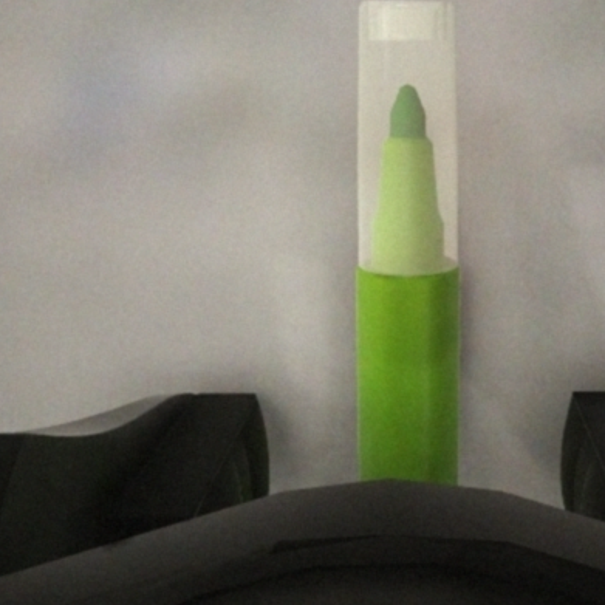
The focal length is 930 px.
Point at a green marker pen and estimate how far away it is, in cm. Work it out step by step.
Pixel: (398, 404)
Endpoints: (357, 374), (459, 375)
Size in pixels = √((459 - 357)² + (375 - 374)²) = 102 px
Physical size ≈ 1.4 cm
Depth = focal length × physical size / size in pixels = 930 × 1.4 / 102 = 12.8 cm
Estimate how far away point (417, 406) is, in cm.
12.7
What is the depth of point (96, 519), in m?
0.10
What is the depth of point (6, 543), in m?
0.07
